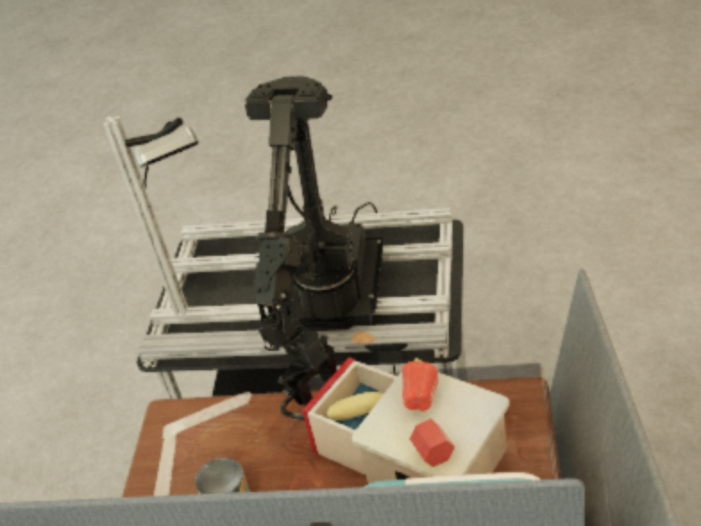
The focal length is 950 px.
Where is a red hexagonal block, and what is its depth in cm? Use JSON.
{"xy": [428, 439], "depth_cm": 112.4}
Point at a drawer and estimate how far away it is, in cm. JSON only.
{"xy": [337, 446], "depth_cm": 127.5}
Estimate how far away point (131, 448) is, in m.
2.32
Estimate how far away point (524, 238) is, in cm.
262.1
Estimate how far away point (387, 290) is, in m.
1.59
